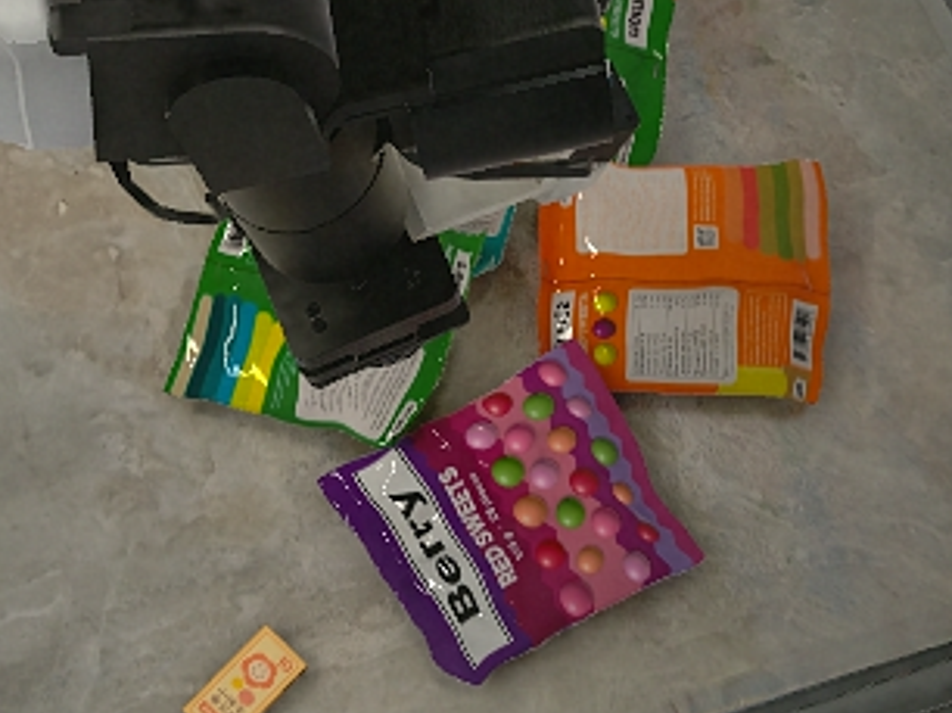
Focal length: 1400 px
What is the width of the purple snack bag located at (449, 499)?
Answer:
around 14.9 cm
